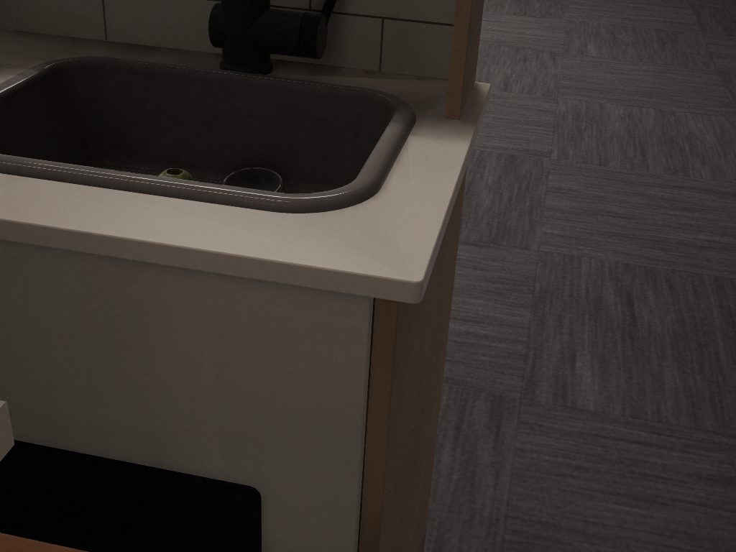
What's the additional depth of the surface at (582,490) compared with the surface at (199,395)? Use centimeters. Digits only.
78.2

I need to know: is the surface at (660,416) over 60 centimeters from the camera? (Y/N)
Y

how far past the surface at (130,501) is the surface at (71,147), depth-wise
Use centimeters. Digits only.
11.8

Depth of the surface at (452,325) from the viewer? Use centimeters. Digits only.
153.9

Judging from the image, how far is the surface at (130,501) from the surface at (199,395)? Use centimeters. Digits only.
8.1

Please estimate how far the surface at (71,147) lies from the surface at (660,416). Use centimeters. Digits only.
103.1

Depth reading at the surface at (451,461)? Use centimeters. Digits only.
123.7

